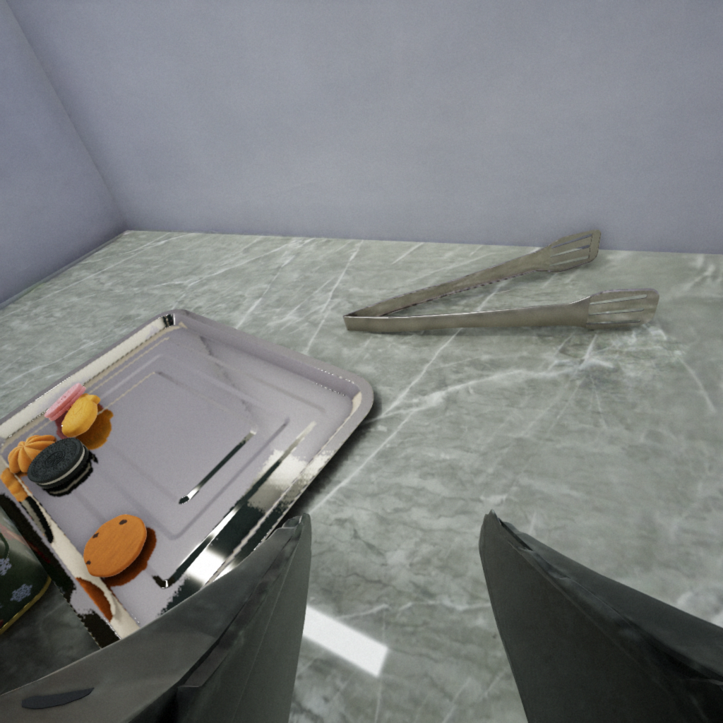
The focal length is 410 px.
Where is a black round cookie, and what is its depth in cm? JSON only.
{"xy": [70, 452], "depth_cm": 37.3}
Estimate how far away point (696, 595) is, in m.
0.222
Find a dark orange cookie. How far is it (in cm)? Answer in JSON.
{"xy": [120, 541], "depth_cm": 29.8}
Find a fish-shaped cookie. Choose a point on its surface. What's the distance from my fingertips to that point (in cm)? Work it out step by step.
Where the fingertips would meet: at (398, 517), depth ≈ 10.3 cm
Fish-shaped cookie: at (75, 414), depth ≈ 40.0 cm
Forward = object depth - fingertip depth = 40.0 - 10.3 = 29.7 cm
Right of the fingertips ≈ -28.7 cm
Down from the fingertips ≈ 1.2 cm
Total distance = √(forward² + right² + down²) = √(29.7² + (-28.7)² + 1.2²) = 41.3 cm
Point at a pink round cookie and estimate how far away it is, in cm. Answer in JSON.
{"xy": [70, 399], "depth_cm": 41.8}
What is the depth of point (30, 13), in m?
0.621
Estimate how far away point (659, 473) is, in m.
0.274
